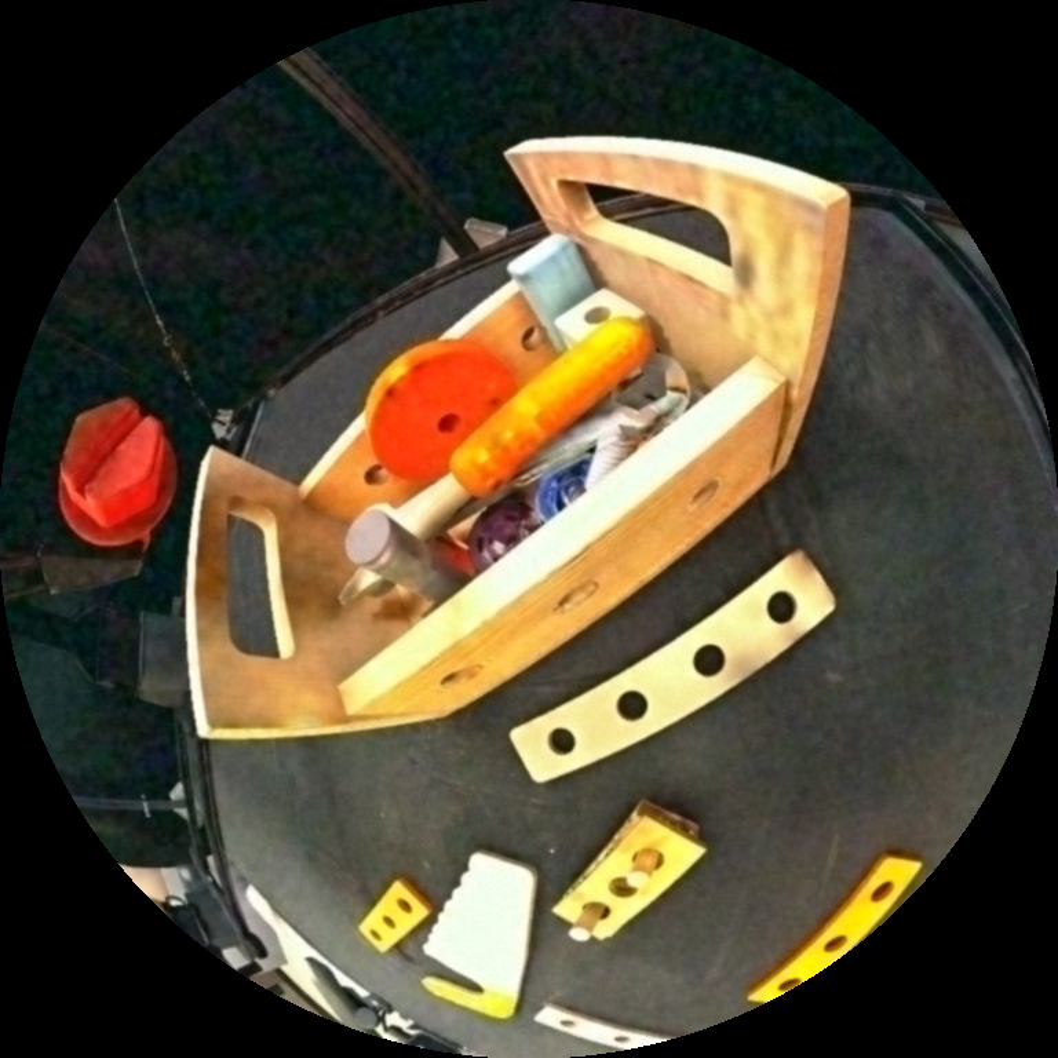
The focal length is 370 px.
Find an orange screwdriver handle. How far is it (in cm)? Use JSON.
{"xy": [583, 372], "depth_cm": 10.7}
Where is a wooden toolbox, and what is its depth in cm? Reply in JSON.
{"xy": [329, 666], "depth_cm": 11.8}
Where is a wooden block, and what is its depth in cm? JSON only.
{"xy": [663, 841], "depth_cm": 9.5}
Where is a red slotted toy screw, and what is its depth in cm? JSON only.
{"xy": [127, 499], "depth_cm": 4.2}
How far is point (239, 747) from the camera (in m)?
0.263
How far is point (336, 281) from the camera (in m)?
0.307
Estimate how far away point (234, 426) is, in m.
0.527
